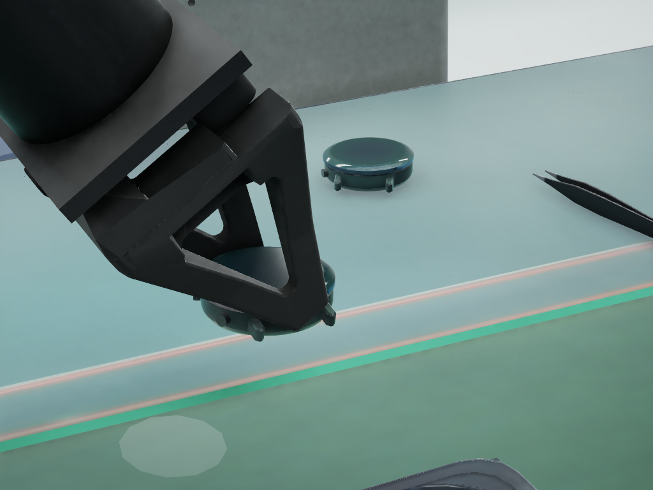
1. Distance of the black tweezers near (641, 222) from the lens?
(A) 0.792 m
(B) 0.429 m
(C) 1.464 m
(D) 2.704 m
(A) 0.792 m
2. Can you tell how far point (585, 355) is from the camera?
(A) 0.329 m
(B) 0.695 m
(B) 0.695 m
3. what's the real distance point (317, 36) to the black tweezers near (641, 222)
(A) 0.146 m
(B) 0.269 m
(B) 0.269 m
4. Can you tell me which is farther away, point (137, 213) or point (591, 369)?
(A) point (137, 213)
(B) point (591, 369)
(B) point (591, 369)
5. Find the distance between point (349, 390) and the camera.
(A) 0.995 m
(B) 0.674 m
(B) 0.674 m
